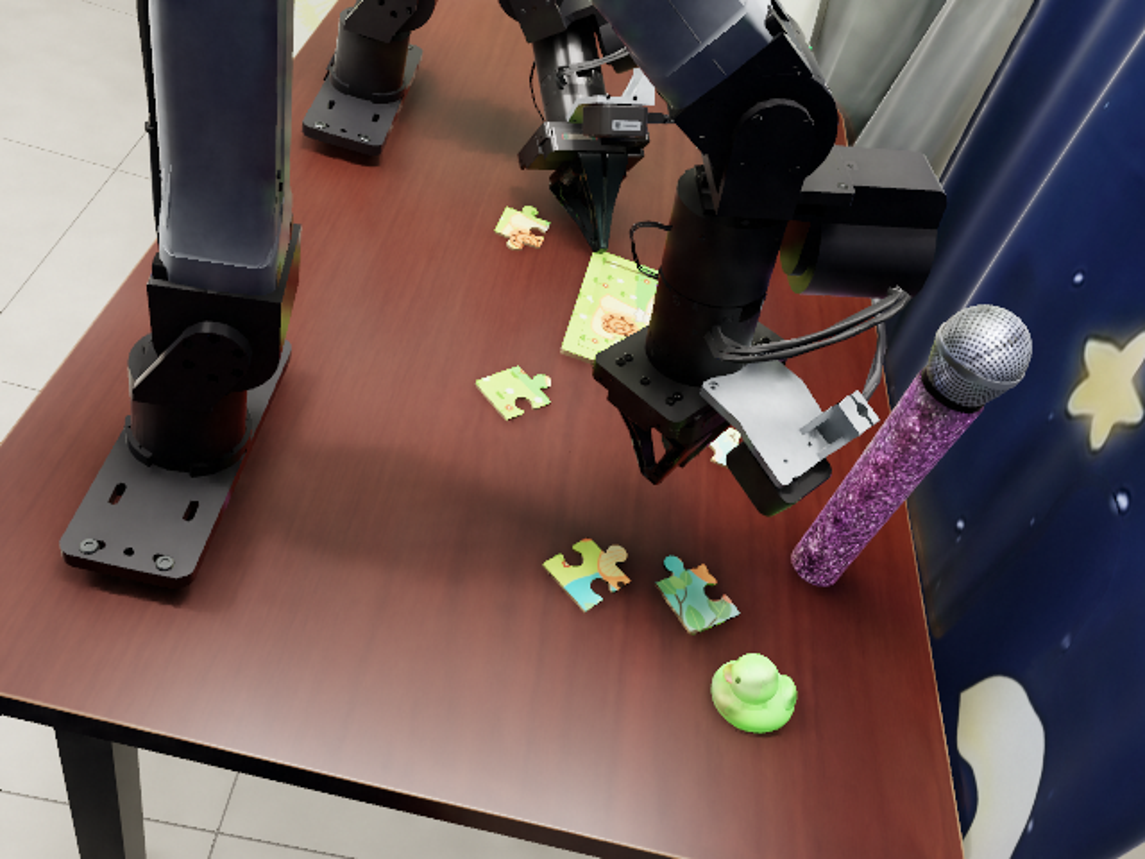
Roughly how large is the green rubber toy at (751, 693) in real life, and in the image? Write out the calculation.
Actual span: about 4.9 cm
Edges: (721, 666), (785, 724)
Span in the image = sqrt((785 - 721)^2 + (724 - 666)^2) = 86 px
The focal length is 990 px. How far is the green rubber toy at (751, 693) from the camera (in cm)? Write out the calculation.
Distance = focal length * actual span / span in the image = 990 * 4.9 / 86 = 56.4 cm
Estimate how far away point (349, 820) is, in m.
1.22
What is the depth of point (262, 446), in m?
0.62
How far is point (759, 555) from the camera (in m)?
0.68
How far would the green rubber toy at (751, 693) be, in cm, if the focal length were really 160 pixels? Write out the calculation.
Distance = focal length * actual span / span in the image = 160 * 4.9 / 86 = 9.1 cm
